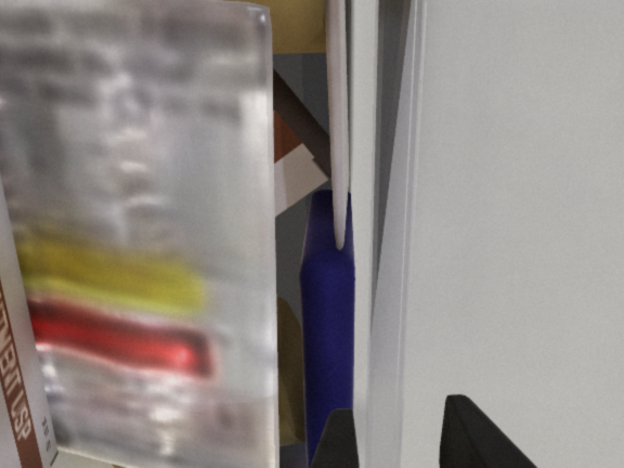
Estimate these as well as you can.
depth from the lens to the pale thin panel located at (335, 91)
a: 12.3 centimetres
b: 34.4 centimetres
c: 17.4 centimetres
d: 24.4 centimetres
a: 12.3 centimetres
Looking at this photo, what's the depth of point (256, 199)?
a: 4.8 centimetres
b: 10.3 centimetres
b: 10.3 centimetres
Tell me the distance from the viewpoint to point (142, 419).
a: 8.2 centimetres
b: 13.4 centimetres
b: 13.4 centimetres
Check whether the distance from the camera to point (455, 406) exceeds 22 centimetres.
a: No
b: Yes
a: No
